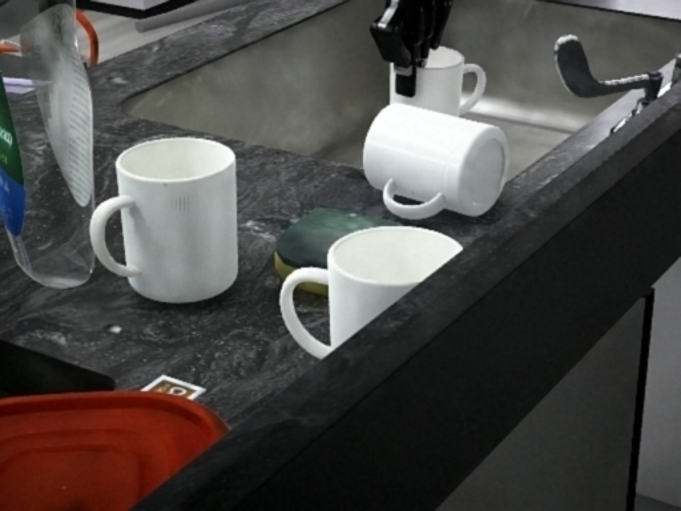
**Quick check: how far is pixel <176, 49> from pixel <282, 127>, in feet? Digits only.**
0.5

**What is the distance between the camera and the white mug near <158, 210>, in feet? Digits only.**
3.0

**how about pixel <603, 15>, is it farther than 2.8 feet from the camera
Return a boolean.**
true

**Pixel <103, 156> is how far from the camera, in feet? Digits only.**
3.9

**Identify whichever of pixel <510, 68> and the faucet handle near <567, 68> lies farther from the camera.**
pixel <510, 68>

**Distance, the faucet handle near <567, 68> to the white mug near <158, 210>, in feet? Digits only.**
1.2

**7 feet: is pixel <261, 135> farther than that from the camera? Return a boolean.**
false

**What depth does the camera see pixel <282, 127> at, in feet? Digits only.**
5.1

